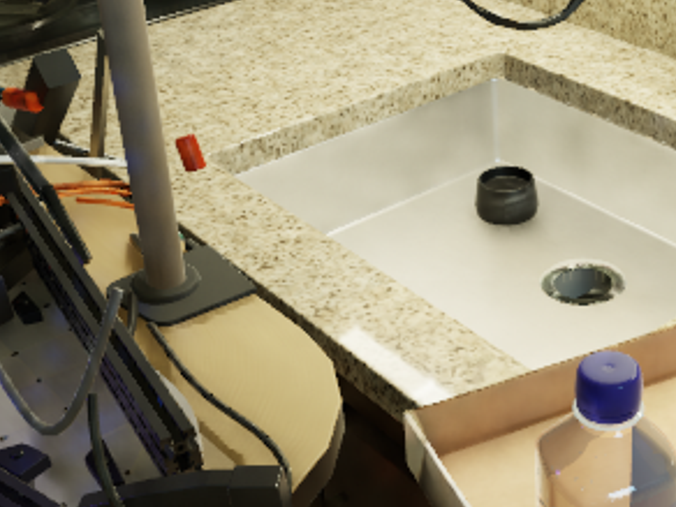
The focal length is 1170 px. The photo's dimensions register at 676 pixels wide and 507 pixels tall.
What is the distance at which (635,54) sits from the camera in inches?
51.41

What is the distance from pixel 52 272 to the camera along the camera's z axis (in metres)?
0.799

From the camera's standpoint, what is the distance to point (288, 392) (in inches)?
29.39

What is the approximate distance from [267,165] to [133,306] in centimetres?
43.2

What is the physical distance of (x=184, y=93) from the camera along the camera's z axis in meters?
1.335

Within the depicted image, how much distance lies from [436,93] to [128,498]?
79.8 centimetres

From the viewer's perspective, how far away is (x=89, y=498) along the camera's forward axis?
637 millimetres

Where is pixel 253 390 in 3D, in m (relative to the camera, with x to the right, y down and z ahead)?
(-0.053, 0.087, 0.753)

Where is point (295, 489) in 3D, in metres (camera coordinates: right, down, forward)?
(-0.024, 0.135, 0.670)

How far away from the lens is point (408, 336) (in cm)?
87.9

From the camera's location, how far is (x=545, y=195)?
1.336 m

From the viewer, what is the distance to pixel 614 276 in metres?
1.173

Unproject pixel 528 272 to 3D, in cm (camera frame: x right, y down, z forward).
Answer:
(19.9, 1.9, 120.1)

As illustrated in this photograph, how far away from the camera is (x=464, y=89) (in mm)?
1345
